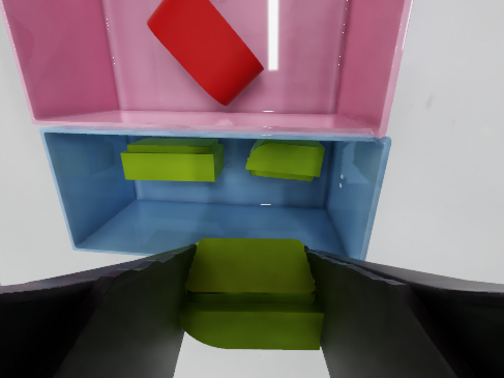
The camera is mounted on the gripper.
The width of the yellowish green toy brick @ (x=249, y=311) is 4.2 cm.
